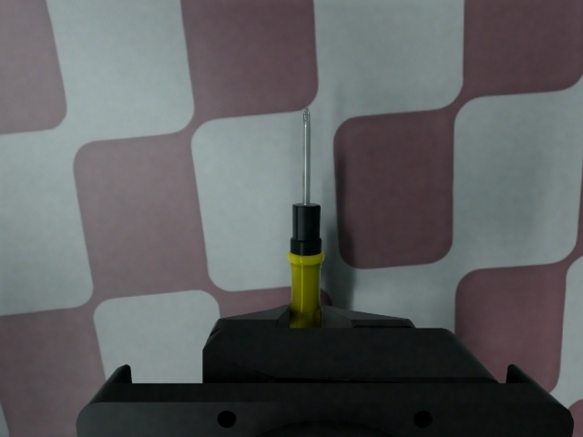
pixel (499, 292) → the yellow handled screwdriver at (304, 295) length:
0.12 metres
pixel (246, 241) or the yellow handled screwdriver at (304, 295) nearer camera:
the yellow handled screwdriver at (304, 295)
direct distance pixel (522, 234)–pixel (137, 399):
0.20 metres
pixel (134, 282) depth value:
0.19 metres
pixel (137, 399) depth:
0.07 metres
pixel (543, 434) z-depth:
0.07 metres
